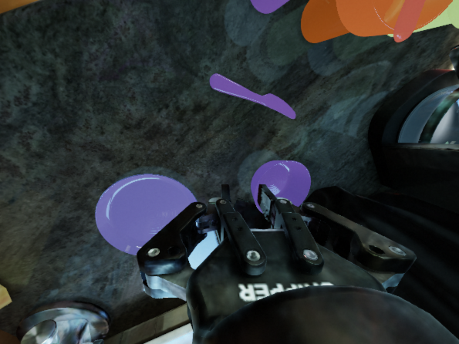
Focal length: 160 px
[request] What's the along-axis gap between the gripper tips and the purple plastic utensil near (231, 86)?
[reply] around 14.4cm
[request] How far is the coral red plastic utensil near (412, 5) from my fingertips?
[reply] around 22.8cm
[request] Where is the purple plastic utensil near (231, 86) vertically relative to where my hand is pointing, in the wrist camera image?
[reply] up: 12.2cm
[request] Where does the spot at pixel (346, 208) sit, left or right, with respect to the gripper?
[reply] right
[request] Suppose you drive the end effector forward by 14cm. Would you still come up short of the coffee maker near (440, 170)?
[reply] nope
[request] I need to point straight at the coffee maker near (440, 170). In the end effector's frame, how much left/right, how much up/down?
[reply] right: 37.0cm, down: 1.2cm
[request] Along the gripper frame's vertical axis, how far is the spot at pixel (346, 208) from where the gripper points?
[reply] down: 14.0cm
